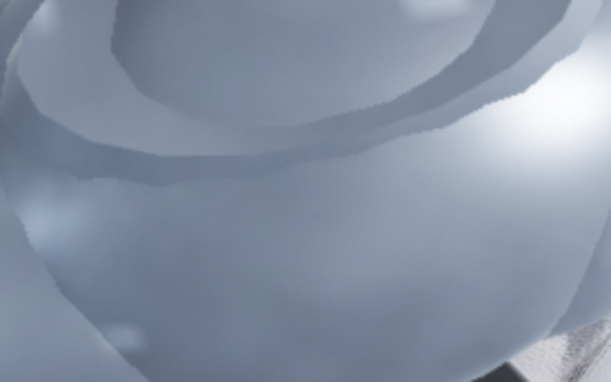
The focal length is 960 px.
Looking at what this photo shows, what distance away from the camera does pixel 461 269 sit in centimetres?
4.4

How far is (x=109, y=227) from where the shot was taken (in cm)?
4.2

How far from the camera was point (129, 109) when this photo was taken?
0.133ft

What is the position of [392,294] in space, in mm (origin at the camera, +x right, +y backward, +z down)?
(4, -44, 5)

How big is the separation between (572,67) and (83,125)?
0.022 metres

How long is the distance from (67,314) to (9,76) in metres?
0.011

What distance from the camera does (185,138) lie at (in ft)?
0.131

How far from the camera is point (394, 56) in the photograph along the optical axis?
0.041 metres

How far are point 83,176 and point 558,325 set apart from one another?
1.07 inches

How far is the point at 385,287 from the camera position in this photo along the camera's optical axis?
0.043 meters

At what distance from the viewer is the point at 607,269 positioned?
4.9 centimetres

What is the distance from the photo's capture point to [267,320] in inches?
1.70

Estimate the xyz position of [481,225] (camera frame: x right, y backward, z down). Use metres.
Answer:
(0.008, -0.043, 0.002)

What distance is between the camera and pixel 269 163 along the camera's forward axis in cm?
4.0

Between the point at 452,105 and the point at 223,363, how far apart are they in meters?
0.016

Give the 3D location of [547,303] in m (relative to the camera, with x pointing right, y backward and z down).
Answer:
(0.012, -0.049, 0.006)
